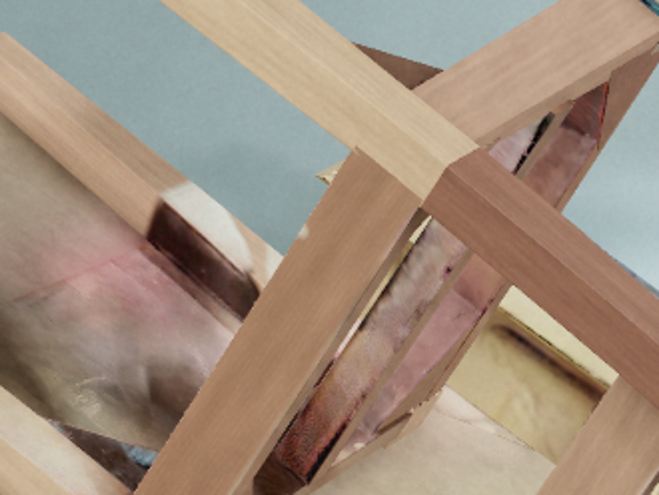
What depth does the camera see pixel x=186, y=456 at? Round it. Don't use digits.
three hundred eighty-seven centimetres
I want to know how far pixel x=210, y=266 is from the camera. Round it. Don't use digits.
four hundred twenty-eight centimetres
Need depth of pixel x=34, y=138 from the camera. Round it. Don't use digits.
four hundred thirty-three centimetres
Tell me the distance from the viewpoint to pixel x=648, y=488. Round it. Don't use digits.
three hundred seventy-two centimetres
